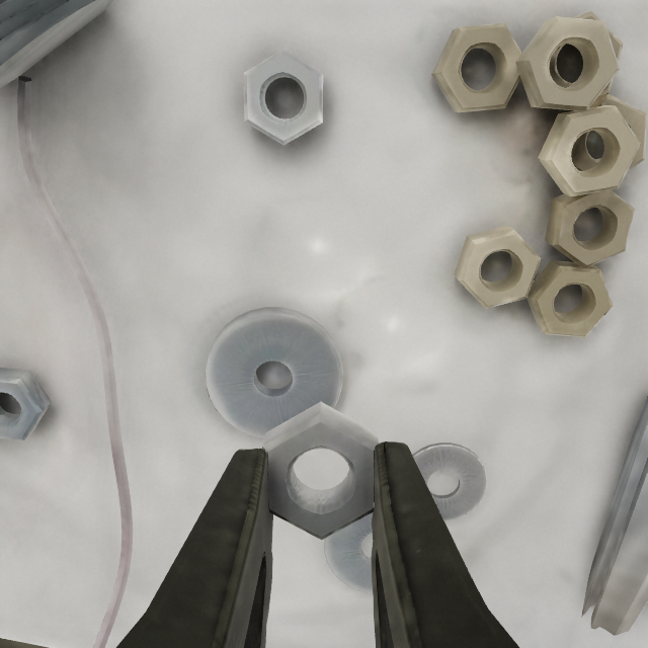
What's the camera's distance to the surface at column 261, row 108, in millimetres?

146

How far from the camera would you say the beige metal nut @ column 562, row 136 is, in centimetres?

14.0

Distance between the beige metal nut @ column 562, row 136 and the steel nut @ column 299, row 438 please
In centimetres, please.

9.0

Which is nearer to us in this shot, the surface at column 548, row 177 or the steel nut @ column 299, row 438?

steel nut @ column 299, row 438

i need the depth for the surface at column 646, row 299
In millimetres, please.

168

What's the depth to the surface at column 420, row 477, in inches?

3.5

